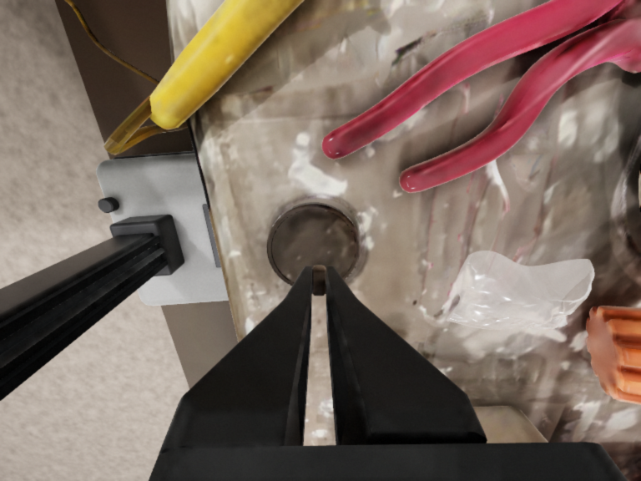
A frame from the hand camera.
Of the clear plastic wrapper at (526, 291) and the red handled pliers at (511, 37), the one nearer the lens is the red handled pliers.
In the real scene, the yellow soldering iron at (228, 40) and the clear plastic wrapper at (526, 291) are separated by 19.3 cm, point to point.
The depth at the yellow soldering iron at (228, 40) is 10.3 cm.
Behind the spot at pixel (314, 93), at a greater camera distance, sits the spot at pixel (628, 246), by 3.2 cm.
